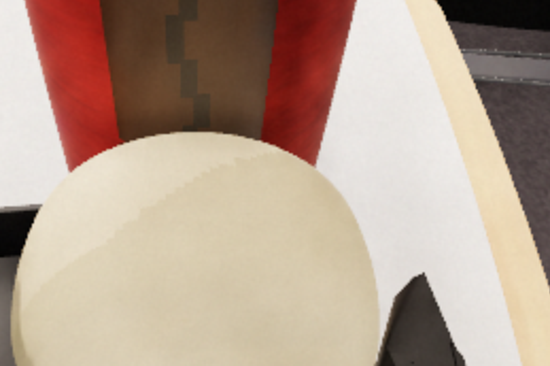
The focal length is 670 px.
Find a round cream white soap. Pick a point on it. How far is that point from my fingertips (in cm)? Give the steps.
Where the fingertips would meet: pixel (195, 299), depth ≈ 13.1 cm
Round cream white soap: pixel (253, 324), depth ≈ 9.6 cm
Ahead = object depth − fingertip depth = 9.6 − 13.1 = -3.5 cm
Right of the fingertips ≈ 0.8 cm
Down from the fingertips ≈ -0.3 cm
Total distance = √(ahead² + right² + down²) = √((-3.5)² + 0.8² + (-0.3)²) = 3.6 cm
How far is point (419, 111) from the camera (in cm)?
47.6
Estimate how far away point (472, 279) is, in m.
0.38
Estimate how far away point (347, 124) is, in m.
0.47
